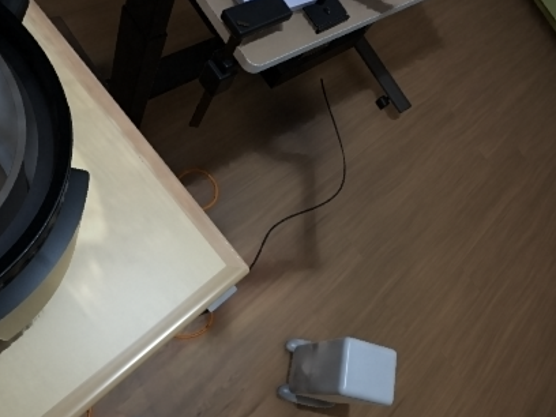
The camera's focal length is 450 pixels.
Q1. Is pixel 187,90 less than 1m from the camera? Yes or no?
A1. no

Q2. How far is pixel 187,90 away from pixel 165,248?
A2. I get 1.11m.

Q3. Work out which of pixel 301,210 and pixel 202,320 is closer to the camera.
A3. It looks like pixel 202,320 is nearer.

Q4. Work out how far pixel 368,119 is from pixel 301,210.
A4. Looks like 0.56m.

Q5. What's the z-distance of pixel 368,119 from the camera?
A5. It's roughly 1.88m from the lens.

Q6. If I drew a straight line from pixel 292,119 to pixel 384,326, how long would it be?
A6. ~0.83m

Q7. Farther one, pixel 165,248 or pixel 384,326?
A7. Looks like pixel 384,326.

